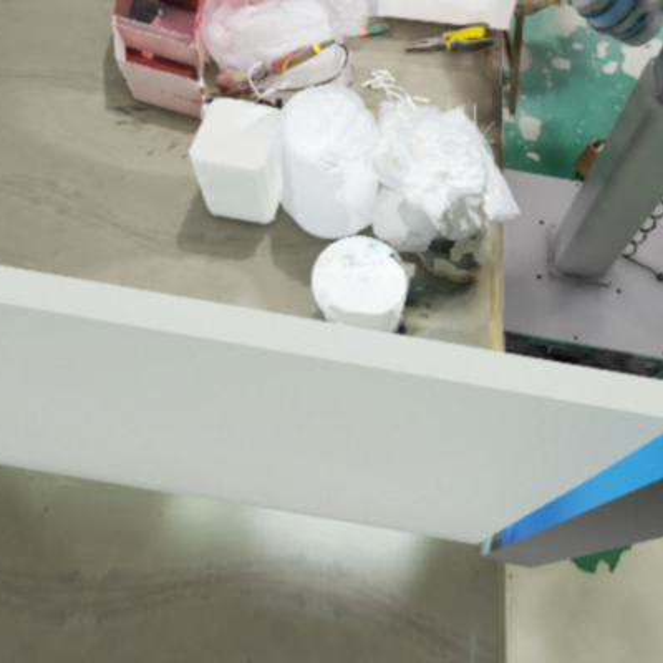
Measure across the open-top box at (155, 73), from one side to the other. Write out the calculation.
Actual span ≈ 13.2 cm
Opposite edges: (147, 102), (167, 31)
Span in the image = sqrt((167 - 147)^2 + (102 - 31)^2) = 74 px
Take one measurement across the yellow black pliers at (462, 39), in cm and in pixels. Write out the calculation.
Actual span ≈ 16.1 cm
Opposite edges: (418, 39), (493, 39)
Span in the image = 493 - 418 = 75 px
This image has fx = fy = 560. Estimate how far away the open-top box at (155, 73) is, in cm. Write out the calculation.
Depth = focal length * actual span / span in the image = 560 * 13.2 / 74 = 99.9 cm
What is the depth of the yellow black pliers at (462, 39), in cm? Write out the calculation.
Depth = focal length * actual span / span in the image = 560 * 16.1 / 75 = 120.2 cm
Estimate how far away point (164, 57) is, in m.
1.048
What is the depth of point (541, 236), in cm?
157.5
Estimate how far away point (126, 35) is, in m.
1.029
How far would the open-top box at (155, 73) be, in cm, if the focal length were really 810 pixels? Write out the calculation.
Depth = focal length * actual span / span in the image = 810 * 13.2 / 74 = 144.5 cm
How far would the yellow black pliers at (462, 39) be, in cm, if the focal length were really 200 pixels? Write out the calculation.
Depth = focal length * actual span / span in the image = 200 * 16.1 / 75 = 42.9 cm
